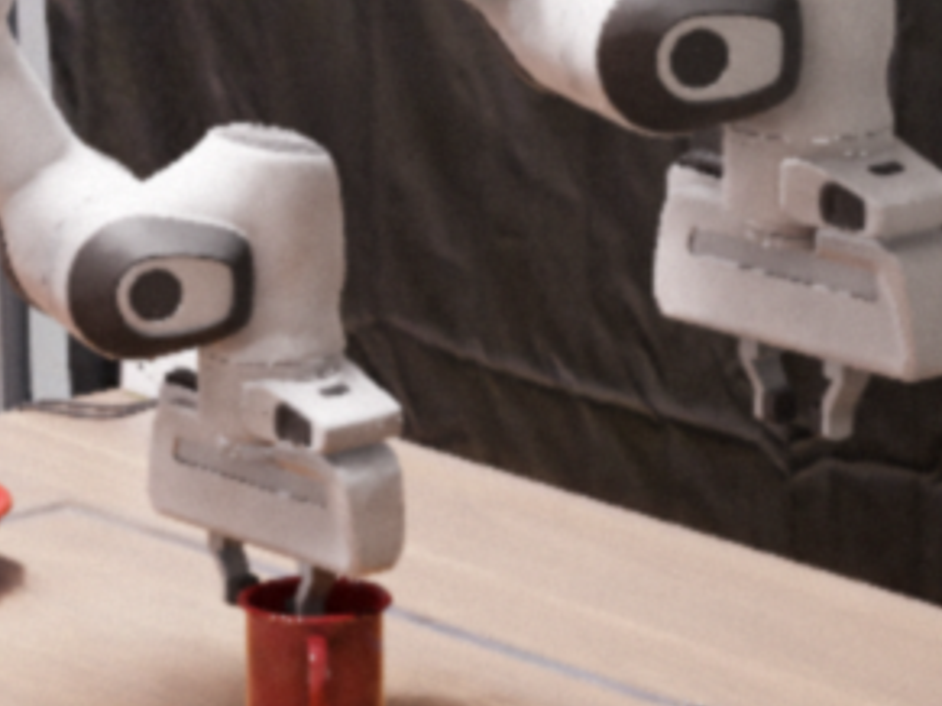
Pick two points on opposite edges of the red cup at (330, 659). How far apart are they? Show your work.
Physical span ~ 8.2 cm
Opposite edges: (246, 659), (384, 659)
Span in pixels = 384 - 246 = 138 px
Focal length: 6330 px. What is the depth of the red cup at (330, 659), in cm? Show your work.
Distance = focal length * physical span / span in pixels = 6330 * 8.2 / 138 = 376.1 cm
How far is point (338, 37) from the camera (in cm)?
436.1
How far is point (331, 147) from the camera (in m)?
4.392
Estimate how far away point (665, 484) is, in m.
4.200
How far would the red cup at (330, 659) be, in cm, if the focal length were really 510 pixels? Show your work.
Distance = focal length * physical span / span in pixels = 510 * 8.2 / 138 = 30.3 cm
